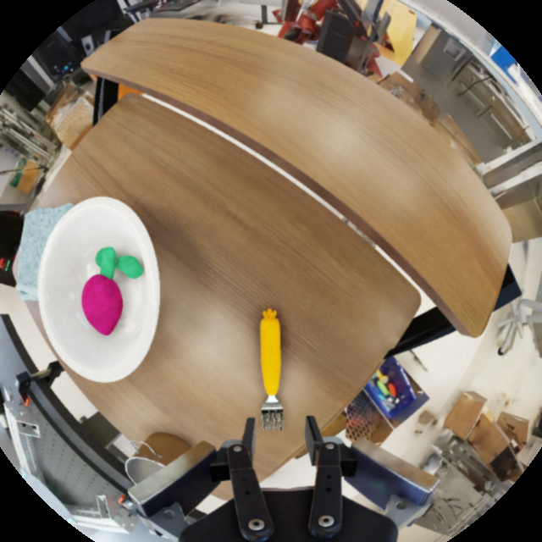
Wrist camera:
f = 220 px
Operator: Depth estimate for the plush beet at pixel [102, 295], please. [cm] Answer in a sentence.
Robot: The depth is 20.4cm.
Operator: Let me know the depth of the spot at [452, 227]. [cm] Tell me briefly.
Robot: Estimated at 13.3cm.
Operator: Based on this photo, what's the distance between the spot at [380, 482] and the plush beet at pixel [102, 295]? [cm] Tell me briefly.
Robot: approx 29.5cm
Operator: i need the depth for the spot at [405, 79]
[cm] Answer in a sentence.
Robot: It's 84.2cm away.
